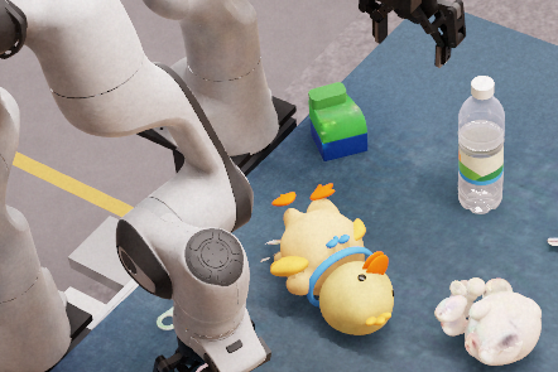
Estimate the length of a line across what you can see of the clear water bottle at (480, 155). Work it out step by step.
Physical size ≈ 6.2 cm
Edge pixels: (458, 155), (503, 155)
Size in the image = 503 - 458 = 45 px
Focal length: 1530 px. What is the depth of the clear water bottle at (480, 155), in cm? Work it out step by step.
Depth = focal length · physical size / size in the image = 1530 · 6.2 / 45 = 210.8 cm
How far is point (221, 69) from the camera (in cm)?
221.1
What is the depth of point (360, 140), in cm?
229.5
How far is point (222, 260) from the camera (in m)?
1.752
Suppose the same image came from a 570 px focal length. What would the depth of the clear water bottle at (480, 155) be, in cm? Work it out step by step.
Depth = focal length · physical size / size in the image = 570 · 6.2 / 45 = 78.5 cm
